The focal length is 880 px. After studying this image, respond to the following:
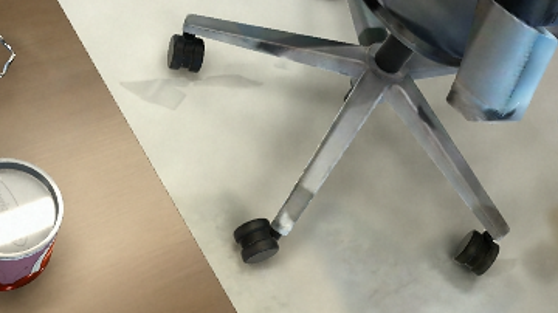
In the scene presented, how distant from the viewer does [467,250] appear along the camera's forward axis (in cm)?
149.8

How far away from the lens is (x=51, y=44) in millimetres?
645

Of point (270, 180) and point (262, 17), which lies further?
point (262, 17)

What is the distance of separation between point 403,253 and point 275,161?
0.269 m

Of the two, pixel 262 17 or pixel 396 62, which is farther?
pixel 262 17

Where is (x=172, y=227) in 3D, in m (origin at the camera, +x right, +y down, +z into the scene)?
(-0.073, 0.049, 0.606)

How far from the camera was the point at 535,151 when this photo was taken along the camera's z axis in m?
1.733

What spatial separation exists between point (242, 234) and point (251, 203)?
10.0 centimetres

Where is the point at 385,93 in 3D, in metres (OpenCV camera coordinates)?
(0.179, -0.106, 1.497)

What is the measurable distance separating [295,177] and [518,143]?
48.7 centimetres

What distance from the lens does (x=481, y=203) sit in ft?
4.861

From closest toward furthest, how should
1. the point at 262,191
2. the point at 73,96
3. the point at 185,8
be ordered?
the point at 73,96, the point at 262,191, the point at 185,8

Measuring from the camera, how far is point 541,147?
68.60 inches

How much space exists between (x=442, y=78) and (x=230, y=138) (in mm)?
483

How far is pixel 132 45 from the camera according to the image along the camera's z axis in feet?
5.062

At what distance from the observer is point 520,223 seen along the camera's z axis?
1.632 meters

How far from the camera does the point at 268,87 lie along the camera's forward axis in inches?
62.85

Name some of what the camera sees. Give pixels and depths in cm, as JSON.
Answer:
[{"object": "purple container", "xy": [2, 268], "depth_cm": 51.3}]
